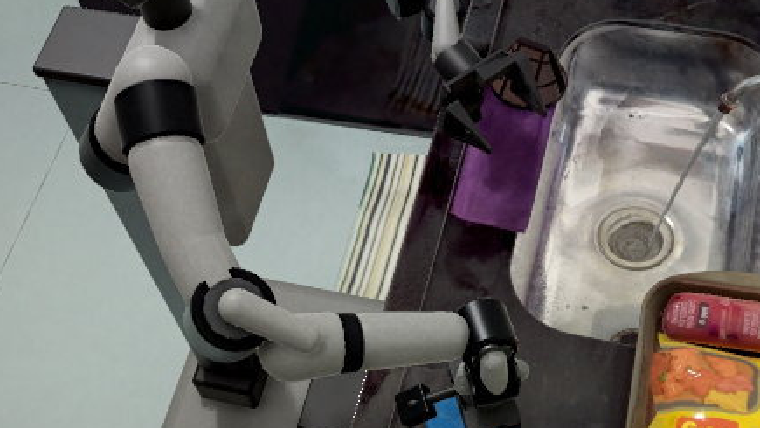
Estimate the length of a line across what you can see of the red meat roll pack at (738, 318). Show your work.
Physical size ≈ 6.5 cm
Opposite edges: (734, 349), (741, 300)
Size in the image = √((741 − 734)² + (349 − 300)²) = 49 px
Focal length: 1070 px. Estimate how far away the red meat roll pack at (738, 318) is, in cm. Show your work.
Distance from the camera = focal length × physical size / size in the image = 1070 × 6.5 / 49 = 141.9 cm
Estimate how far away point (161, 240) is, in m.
1.10
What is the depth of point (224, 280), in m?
1.08
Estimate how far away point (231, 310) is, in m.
1.05
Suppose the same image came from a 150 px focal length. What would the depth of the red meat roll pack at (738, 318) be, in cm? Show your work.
Distance from the camera = focal length × physical size / size in the image = 150 × 6.5 / 49 = 19.9 cm
